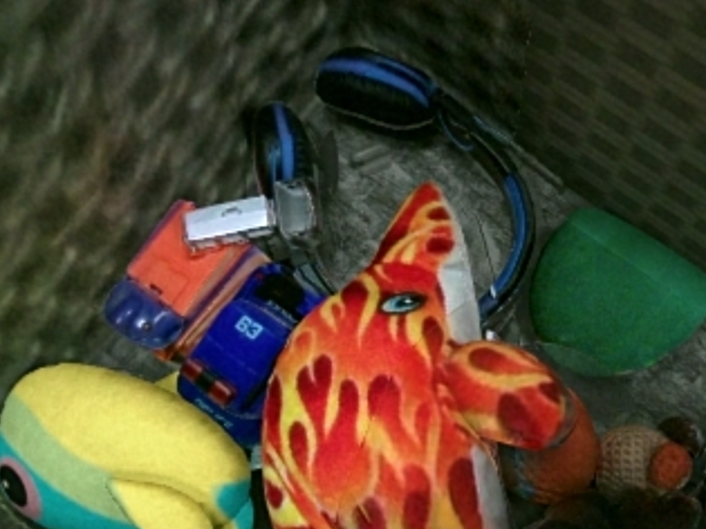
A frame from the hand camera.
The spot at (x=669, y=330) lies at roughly 0.344 m from the camera.
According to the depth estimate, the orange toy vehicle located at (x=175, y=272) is 0.358 m from the camera.
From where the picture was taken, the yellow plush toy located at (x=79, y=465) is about 0.311 m away.
